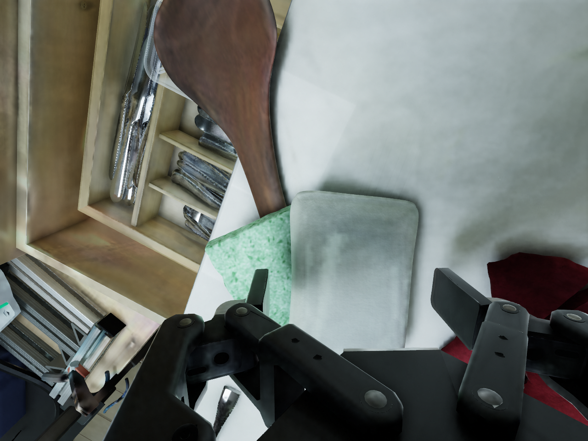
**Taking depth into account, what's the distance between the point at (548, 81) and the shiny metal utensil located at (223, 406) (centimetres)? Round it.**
Roughly 31 centimeters

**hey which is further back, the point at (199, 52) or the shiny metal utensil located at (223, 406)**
The shiny metal utensil located at (223, 406)

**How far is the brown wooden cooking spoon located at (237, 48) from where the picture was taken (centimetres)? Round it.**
Roughly 16 centimeters

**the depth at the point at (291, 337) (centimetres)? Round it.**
Roughly 9 centimeters

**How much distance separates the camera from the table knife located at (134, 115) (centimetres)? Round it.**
Roughly 38 centimeters

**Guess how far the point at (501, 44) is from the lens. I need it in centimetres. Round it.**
Roughly 14 centimeters

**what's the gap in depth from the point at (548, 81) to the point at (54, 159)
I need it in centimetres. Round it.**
Roughly 24 centimeters

